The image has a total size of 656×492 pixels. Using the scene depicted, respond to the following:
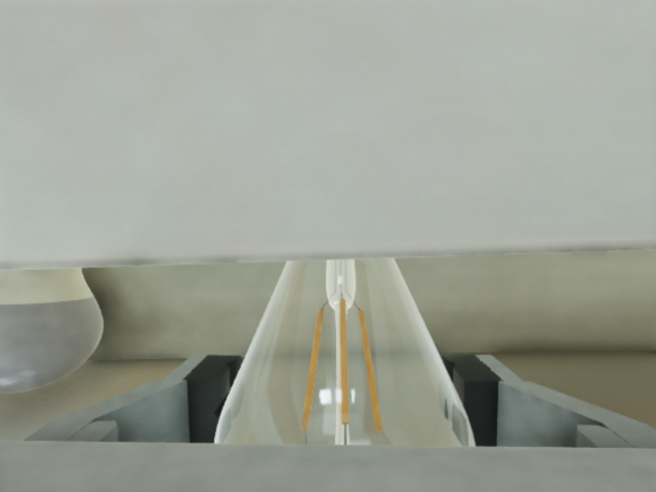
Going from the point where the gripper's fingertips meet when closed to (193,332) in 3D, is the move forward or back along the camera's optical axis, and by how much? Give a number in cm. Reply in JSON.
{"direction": "forward", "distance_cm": 9.5}

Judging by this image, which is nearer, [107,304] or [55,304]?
[55,304]

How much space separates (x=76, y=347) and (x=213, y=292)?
0.234 ft

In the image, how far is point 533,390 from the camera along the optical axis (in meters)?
0.06

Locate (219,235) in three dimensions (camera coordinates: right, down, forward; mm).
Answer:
(-22, -2, 55)

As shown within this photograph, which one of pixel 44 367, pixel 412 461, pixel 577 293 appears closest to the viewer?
pixel 412 461

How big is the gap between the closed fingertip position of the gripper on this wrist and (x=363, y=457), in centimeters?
5.6

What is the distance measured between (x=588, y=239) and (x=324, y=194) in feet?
0.17

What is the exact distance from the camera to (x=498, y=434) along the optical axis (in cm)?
6.9

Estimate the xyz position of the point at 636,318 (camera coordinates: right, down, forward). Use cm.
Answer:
(19.0, 4.5, 17.2)

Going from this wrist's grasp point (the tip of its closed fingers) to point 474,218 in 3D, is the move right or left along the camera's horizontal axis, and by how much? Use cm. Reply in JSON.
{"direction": "right", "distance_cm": 2.4}

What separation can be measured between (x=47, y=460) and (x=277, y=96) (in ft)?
0.20

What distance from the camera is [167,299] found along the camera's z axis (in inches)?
7.09

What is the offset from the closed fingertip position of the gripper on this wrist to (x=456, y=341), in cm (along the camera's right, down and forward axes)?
(7.9, 2.1, 9.1)

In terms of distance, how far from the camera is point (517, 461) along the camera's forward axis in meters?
0.03

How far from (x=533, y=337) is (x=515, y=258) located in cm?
5.4

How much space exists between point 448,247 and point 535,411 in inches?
1.69

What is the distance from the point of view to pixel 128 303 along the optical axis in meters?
0.18

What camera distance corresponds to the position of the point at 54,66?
0.166 feet

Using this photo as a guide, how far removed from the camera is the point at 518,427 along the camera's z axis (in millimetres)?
65

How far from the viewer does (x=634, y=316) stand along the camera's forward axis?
172 mm

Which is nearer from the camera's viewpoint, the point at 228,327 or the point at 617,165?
the point at 617,165

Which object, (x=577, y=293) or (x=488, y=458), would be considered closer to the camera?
(x=488, y=458)

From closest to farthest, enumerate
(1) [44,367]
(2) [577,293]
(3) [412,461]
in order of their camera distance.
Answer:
(3) [412,461] → (1) [44,367] → (2) [577,293]

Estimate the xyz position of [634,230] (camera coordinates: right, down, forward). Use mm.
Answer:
(58, -3, 53)

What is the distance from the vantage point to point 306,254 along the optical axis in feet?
0.18
